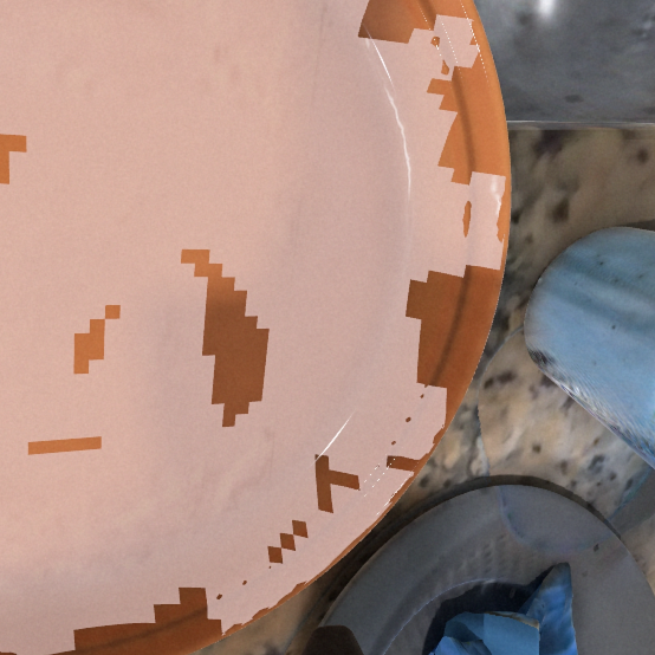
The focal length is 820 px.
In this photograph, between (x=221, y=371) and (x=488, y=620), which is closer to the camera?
(x=221, y=371)

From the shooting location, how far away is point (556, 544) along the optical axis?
0.328 meters

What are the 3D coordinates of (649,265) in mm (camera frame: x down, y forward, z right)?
(-19, 253, 99)

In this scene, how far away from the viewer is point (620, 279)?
25.8 centimetres

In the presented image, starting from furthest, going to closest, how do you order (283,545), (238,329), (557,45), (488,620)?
(557,45)
(488,620)
(283,545)
(238,329)

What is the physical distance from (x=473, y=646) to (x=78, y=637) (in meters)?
0.142

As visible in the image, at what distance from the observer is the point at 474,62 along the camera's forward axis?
218 mm

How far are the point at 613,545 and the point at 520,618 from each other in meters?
0.056

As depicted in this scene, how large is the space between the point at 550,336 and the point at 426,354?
5.1 cm

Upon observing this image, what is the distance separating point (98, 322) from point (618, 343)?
151 millimetres

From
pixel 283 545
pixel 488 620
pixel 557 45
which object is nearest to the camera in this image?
pixel 283 545

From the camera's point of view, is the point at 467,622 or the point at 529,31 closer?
the point at 467,622

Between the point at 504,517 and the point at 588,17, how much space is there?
259 millimetres

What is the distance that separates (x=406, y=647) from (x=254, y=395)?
5.54 inches

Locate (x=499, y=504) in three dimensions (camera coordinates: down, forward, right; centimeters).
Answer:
(6.7, 31.0, 6.5)

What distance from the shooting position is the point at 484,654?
0.982 ft

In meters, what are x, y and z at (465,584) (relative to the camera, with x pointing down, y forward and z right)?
(0.104, 0.331, 0.056)

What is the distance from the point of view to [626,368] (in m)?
0.242

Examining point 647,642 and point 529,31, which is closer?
point 647,642

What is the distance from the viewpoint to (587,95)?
401 mm

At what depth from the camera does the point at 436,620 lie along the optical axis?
328 millimetres

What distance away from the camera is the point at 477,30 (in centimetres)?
21.3

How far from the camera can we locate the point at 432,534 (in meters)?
0.300
